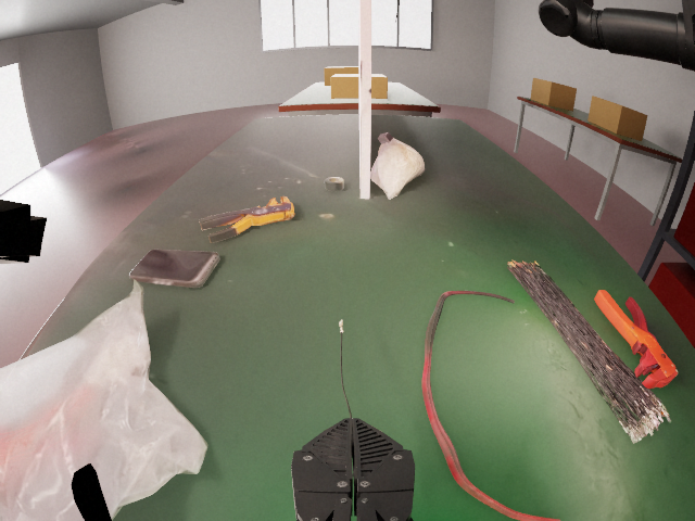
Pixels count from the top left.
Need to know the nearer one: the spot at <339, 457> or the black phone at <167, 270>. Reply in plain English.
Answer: the spot at <339, 457>
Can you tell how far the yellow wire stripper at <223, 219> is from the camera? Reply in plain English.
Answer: The yellow wire stripper at <223, 219> sits about 55.6 cm away.
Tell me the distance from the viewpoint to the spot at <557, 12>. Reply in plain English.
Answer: Around 34.1 cm.
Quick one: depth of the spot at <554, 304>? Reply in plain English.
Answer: 36.6 cm or so.
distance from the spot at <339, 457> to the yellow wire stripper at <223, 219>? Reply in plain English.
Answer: I'd say 50.2 cm.
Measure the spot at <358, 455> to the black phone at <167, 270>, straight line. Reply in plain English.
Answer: Straight line: 40.5 cm.
